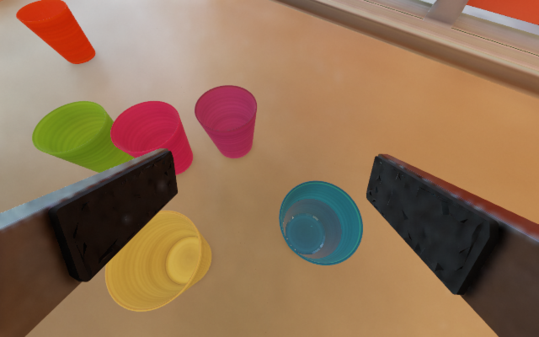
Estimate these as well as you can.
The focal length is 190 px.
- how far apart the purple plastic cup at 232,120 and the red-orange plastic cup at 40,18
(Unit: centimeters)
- 42.0 centimeters
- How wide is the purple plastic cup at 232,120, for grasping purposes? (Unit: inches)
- 2.9 inches
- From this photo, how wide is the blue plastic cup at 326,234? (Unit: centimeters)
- 7.6 centimeters
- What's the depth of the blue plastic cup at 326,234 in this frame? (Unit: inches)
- 8.1 inches
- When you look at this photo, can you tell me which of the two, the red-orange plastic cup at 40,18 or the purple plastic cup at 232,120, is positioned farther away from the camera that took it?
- The red-orange plastic cup
